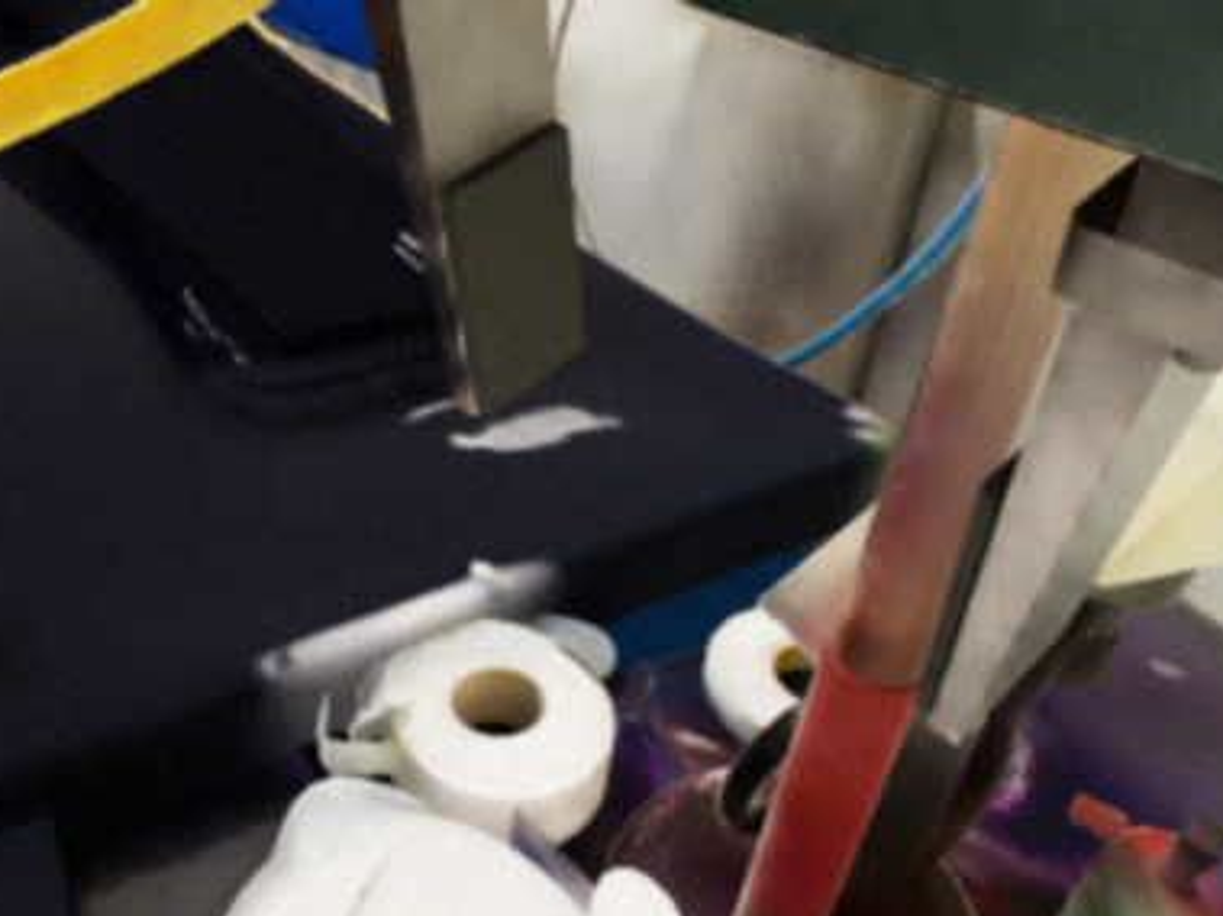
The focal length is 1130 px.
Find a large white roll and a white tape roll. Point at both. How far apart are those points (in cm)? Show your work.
Large white roll: at (375, 875), depth: about 37.3 cm
White tape roll: at (408, 704), depth: about 43.0 cm
Gap in the image plane: about 5.1 cm
Depth gap = 43.0 - 37.3 = 5.7 cm
Total distance = sqrt(gap in the image plane^2 + depth gap^2) = sqrt(5.1^2 + 5.7^2) = 7.6 cm
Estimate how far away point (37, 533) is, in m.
0.48
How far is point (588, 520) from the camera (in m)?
0.52
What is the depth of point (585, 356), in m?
0.64
